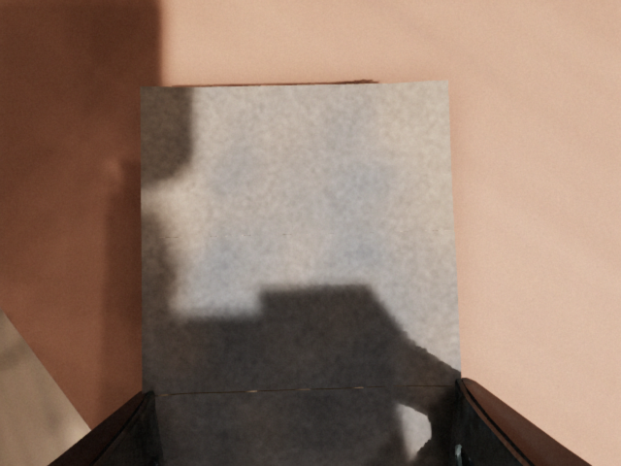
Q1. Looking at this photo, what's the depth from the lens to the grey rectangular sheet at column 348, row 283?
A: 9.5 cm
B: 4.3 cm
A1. A

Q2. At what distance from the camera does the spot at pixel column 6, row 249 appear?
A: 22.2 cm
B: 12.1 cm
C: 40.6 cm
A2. B

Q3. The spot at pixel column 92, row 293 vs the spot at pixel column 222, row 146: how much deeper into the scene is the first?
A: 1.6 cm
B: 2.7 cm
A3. B

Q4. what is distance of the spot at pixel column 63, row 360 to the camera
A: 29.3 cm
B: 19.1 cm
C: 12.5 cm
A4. C

